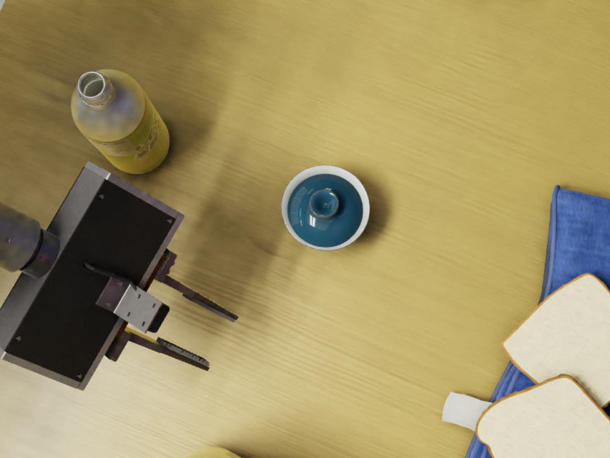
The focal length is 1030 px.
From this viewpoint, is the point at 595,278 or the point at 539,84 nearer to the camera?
the point at 595,278

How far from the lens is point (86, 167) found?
0.806 m

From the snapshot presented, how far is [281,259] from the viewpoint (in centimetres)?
101.8

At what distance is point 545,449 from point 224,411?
30.2 centimetres

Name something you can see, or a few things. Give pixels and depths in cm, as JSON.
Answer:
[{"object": "teacup bowl", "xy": [300, 176], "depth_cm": 98.2}, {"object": "drink bottle", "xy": [121, 128], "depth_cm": 89.2}, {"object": "bread slice", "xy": [575, 346], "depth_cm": 95.1}, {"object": "teal teacup lid", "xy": [321, 216], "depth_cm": 94.8}]

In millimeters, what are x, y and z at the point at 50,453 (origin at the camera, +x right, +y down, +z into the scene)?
(-245, 215, 995)

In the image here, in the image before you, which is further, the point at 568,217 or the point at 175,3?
the point at 175,3

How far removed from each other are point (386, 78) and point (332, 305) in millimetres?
236

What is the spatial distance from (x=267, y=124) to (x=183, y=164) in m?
0.094

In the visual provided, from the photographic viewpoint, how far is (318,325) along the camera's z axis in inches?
39.59

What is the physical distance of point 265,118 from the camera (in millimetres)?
1042

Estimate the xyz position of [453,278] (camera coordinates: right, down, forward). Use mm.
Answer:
(145, 49, 1008)

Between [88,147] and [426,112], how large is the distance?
0.342 metres

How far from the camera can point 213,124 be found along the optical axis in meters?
1.043

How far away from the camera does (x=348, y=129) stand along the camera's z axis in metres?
1.037

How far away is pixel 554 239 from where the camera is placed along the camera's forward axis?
0.982 meters

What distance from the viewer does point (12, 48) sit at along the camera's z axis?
1064mm

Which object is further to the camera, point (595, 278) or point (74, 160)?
point (74, 160)
